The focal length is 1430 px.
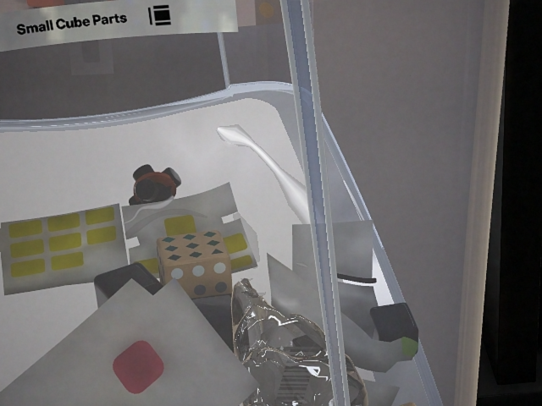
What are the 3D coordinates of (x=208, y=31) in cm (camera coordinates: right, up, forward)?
(-1.7, 4.8, 40.2)

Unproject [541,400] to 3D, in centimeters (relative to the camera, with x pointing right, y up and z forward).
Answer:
(10.9, -8.0, 57.9)

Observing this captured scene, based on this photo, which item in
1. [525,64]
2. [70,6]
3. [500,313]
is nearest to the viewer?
[70,6]

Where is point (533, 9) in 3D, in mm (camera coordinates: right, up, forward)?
(92, 67, 499)

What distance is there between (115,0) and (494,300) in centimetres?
23.9

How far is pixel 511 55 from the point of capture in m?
0.51

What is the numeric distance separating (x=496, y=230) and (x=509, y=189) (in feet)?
0.08

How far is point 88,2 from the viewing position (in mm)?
396

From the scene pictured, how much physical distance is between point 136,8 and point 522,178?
19.4cm

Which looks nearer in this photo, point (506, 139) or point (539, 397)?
point (506, 139)

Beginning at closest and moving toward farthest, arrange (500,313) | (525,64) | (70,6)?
1. (70,6)
2. (525,64)
3. (500,313)

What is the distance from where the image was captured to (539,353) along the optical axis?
23.60 inches

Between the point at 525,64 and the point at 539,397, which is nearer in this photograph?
the point at 525,64

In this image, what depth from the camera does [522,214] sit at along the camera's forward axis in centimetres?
54.2

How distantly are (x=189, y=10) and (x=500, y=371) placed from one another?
0.810ft

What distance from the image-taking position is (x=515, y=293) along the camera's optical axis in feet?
1.84

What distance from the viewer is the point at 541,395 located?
1.897ft

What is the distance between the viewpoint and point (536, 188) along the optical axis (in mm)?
536

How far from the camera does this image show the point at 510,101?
517 mm

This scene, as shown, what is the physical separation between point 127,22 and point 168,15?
0.01 m

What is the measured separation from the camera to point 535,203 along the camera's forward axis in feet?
1.77

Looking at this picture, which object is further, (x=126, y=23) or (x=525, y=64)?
(x=525, y=64)
